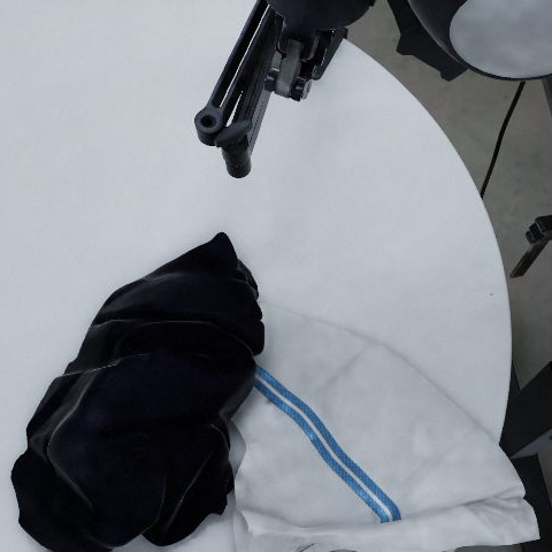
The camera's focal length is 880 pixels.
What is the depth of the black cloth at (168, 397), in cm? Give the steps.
Physical span ≈ 18.2 cm
Edges: (61, 375), (234, 412)
Span in the image = √((234 - 61)² + (412 - 375)²) = 177 px
Depth = focal length · physical span / span in the image = 880 · 18.2 / 177 = 90.5 cm
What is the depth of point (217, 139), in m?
0.78
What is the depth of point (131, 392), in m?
0.82
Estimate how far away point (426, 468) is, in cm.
90.3
